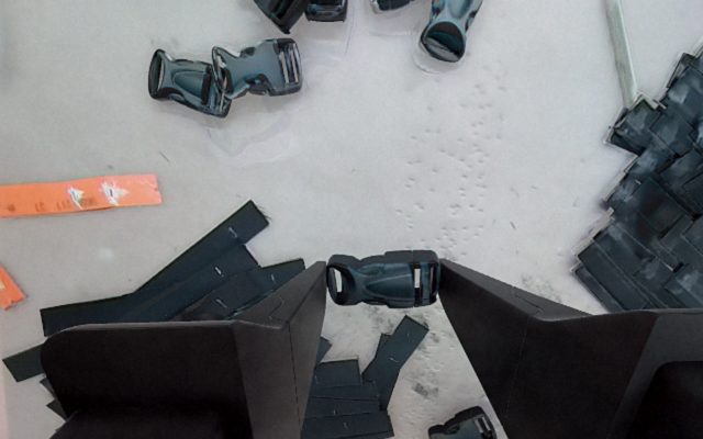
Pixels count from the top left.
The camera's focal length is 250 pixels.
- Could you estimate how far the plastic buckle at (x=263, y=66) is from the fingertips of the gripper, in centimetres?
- Approximately 12.8 cm.
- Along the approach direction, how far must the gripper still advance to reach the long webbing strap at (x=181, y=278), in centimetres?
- Approximately 5.7 cm.
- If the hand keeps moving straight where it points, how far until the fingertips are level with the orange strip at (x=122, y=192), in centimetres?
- Approximately 6.7 cm.
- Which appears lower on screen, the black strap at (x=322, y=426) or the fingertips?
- The black strap at (x=322, y=426).
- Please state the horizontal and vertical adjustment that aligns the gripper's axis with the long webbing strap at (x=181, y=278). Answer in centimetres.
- Left: 12.7 cm, down: 3.6 cm.
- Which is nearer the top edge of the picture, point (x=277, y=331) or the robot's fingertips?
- The robot's fingertips.
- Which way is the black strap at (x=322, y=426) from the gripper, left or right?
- Left.
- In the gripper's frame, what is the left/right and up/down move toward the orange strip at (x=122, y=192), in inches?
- Left: 6.3 in, up: 0.9 in.
